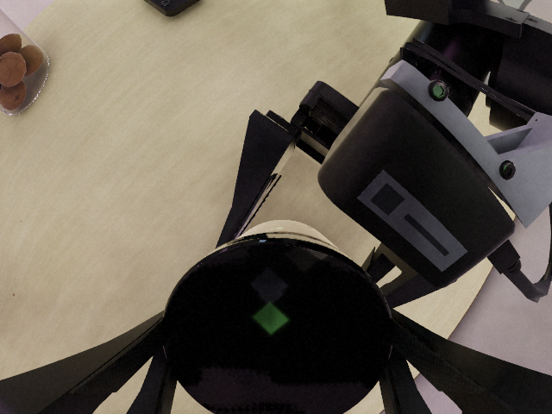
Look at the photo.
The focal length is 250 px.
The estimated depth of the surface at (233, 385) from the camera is 0.076 metres.
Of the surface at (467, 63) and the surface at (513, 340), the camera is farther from the surface at (513, 340).
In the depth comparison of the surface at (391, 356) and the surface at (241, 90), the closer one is the surface at (391, 356).
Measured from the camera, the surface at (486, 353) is 0.194 metres away.
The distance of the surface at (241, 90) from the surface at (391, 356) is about 0.222 metres.
